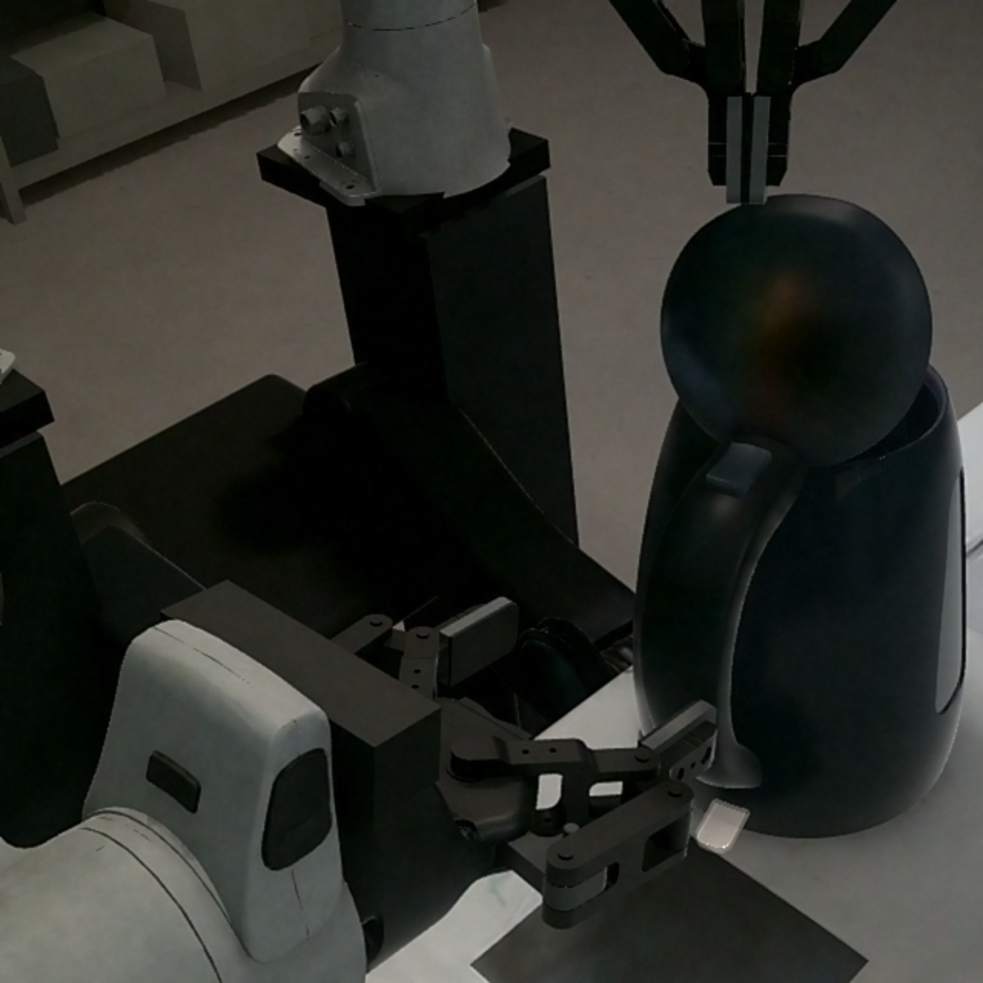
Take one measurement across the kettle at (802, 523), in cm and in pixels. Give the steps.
Physical size ≈ 14.1 cm
Endpoints: (645, 523), (966, 523)
Size in pixels = 966 - 645 = 321 px
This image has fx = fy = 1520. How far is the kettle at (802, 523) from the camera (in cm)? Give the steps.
Depth = focal length · physical size / size in pixels = 1520 · 14.1 / 321 = 66.8 cm
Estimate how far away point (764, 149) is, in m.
0.530
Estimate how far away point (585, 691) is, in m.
1.081
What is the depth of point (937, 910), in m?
0.680
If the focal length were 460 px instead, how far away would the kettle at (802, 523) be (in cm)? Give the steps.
Depth = focal length · physical size / size in pixels = 460 · 14.1 / 321 = 20.2 cm
